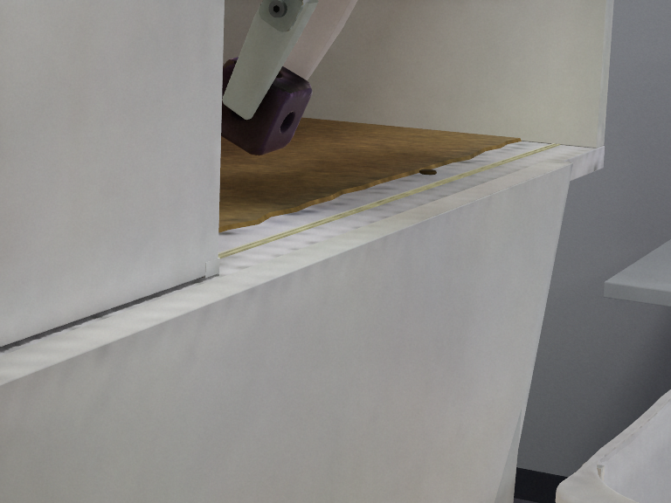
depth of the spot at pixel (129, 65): 592 millimeters
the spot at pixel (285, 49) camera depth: 805 millimeters
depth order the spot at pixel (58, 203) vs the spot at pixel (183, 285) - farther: the spot at pixel (183, 285)
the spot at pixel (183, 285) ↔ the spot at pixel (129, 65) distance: 94 millimeters
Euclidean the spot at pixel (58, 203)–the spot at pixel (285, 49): 263 millimeters
